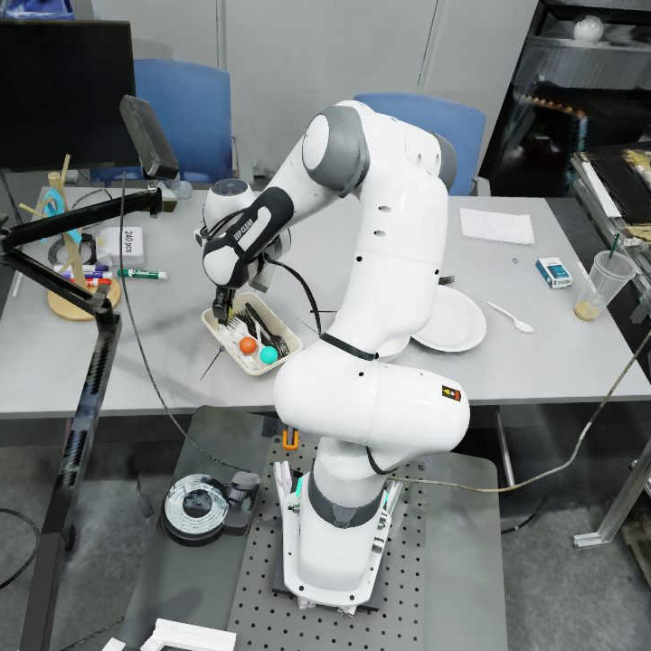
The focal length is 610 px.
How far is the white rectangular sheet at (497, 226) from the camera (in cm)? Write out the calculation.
Actual size ~ 22.0 cm
Opposite edges: (461, 223), (533, 230)
Size in the image = sqrt((533 - 461)**2 + (230 - 223)**2) = 72 px
Distance = focal length * actual size / size in the image = 610 * 22.0 / 72 = 186.4 cm
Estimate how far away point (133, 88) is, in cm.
140.8
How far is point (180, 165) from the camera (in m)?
2.153
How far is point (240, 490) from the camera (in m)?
1.068
